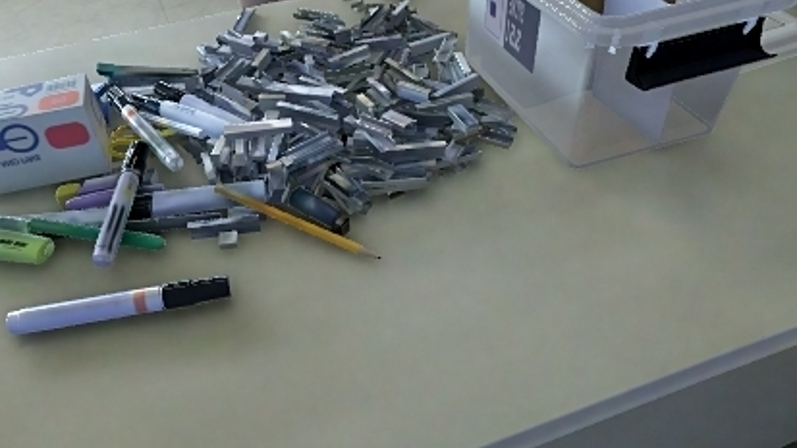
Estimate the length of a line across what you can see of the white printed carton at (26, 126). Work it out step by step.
Real span ≈ 8.2 cm
Edges: (18, 86), (38, 185)
Span in pixels = sqrt((38 - 18)^2 + (185 - 86)^2) = 101 px
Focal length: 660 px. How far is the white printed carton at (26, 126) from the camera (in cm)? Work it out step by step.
Distance = focal length * real span / span in pixels = 660 * 8.2 / 101 = 53.6 cm
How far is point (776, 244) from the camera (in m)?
0.464
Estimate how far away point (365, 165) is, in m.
0.524
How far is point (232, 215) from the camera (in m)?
0.508
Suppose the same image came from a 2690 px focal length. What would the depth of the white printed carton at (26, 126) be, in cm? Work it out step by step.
Distance = focal length * real span / span in pixels = 2690 * 8.2 / 101 = 218.4 cm
